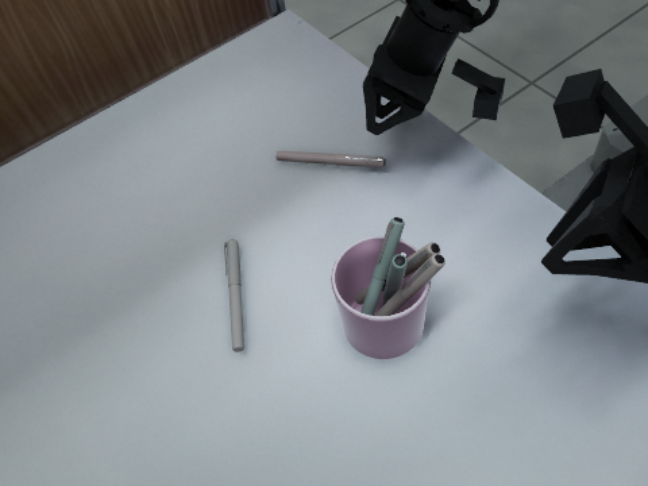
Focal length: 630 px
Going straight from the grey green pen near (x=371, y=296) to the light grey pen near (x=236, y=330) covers 149 millimetres.
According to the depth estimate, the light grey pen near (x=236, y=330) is 655 millimetres from the camera.
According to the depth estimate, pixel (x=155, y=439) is 610 millimetres from the camera.
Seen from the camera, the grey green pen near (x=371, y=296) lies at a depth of 613 millimetres.
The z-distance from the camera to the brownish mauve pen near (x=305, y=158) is 786 millimetres.
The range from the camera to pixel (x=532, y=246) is 693 millimetres.
